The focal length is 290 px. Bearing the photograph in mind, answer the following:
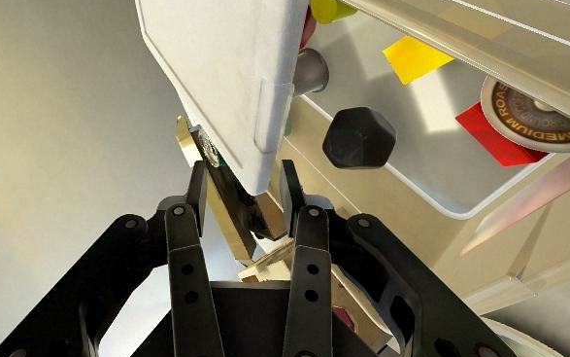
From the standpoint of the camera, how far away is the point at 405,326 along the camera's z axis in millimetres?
116

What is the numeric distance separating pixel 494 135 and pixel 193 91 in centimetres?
25.3

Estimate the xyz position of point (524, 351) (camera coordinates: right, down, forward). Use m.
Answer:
(0.189, 0.136, 0.302)

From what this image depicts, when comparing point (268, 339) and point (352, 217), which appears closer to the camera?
point (268, 339)

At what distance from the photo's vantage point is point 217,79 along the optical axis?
0.229 m

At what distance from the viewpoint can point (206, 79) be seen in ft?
0.816

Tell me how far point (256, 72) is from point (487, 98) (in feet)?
0.403

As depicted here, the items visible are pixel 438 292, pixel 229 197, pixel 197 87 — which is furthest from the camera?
pixel 229 197

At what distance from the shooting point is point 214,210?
0.525 meters

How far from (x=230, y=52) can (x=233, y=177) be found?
16.58 inches

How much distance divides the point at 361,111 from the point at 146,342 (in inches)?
9.06

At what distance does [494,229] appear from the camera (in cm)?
19.2

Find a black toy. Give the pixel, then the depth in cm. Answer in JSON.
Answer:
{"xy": [364, 128], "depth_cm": 24.9}

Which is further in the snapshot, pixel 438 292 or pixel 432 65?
pixel 432 65

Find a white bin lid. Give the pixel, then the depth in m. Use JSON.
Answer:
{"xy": [233, 18], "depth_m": 0.170}

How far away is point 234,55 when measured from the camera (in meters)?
0.189

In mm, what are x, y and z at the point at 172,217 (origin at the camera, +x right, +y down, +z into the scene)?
(-47, 15, 113)

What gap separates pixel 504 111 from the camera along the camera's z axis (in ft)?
0.537

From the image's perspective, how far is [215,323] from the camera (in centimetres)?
8.2
